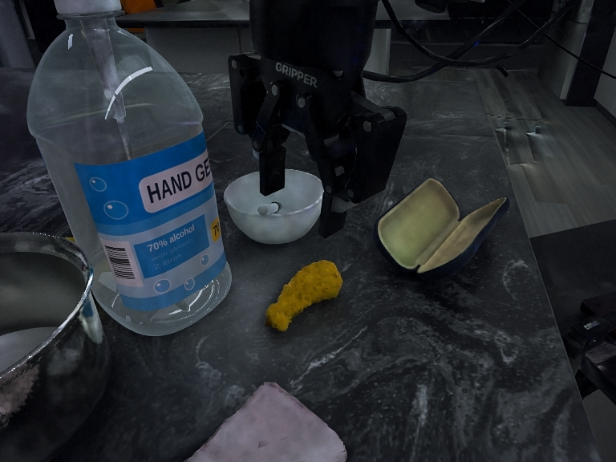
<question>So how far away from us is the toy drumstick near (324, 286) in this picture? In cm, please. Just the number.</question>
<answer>40.2</answer>
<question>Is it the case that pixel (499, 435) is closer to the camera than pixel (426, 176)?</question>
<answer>Yep.</answer>
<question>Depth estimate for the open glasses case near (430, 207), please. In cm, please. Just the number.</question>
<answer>52.4</answer>
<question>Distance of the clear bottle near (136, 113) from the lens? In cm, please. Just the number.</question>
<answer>29.6</answer>
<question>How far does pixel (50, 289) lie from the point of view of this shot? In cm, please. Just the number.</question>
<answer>37.2</answer>
